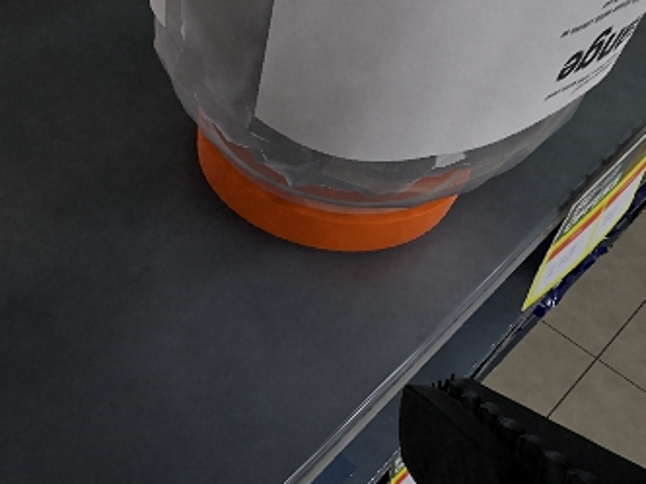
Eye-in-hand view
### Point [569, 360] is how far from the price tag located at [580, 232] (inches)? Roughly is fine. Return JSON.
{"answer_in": 64}

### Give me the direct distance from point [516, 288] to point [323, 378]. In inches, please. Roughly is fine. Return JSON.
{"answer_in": 23}

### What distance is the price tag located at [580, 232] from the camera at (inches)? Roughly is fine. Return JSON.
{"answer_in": 13}

